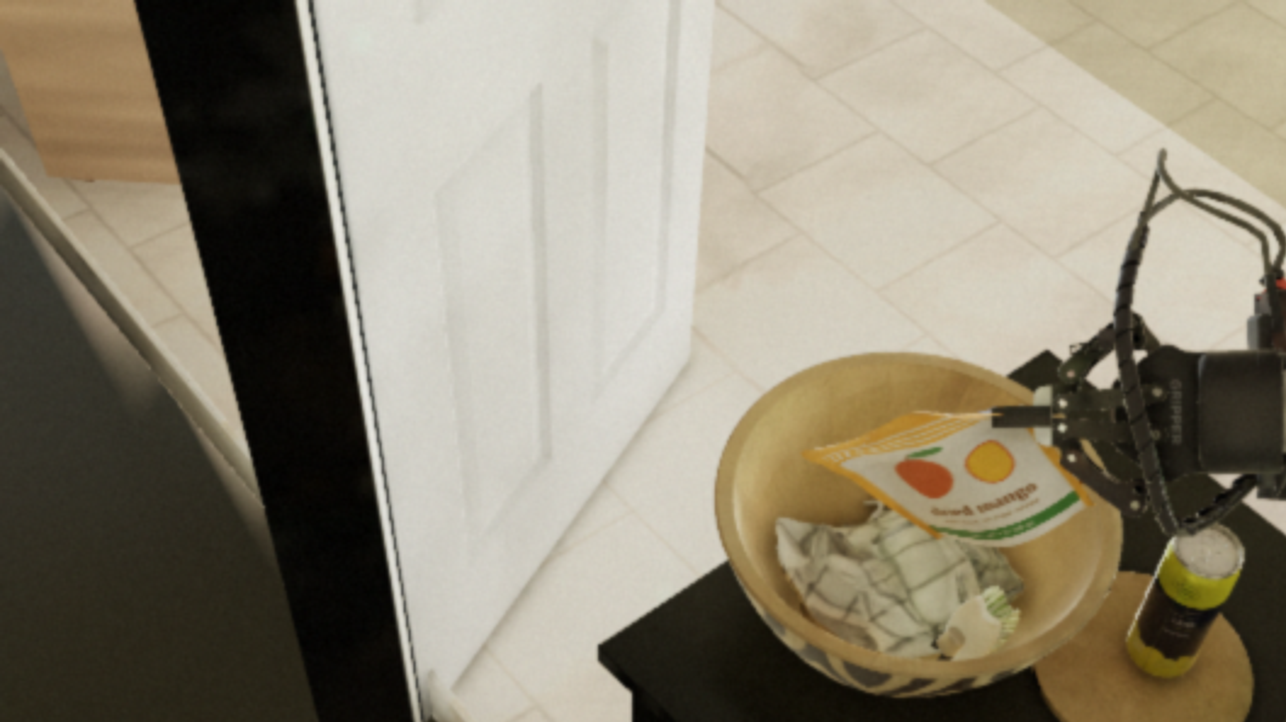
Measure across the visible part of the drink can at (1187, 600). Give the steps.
Real span ≈ 5.5 cm
Opposite edges: (1152, 583), (1217, 615)
Apparent span = √((1217 − 1152)² + (615 − 583)²) = 72 px
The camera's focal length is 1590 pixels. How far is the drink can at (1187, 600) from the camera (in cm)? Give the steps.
Distance from the camera = focal length × real span ÷ apparent span = 1590 × 5.5 ÷ 72 = 121.5 cm
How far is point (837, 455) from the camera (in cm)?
106.9
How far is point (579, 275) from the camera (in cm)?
193.8
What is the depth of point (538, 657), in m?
2.138
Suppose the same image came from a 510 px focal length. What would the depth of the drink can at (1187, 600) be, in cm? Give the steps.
Distance from the camera = focal length × real span ÷ apparent span = 510 × 5.5 ÷ 72 = 39.0 cm
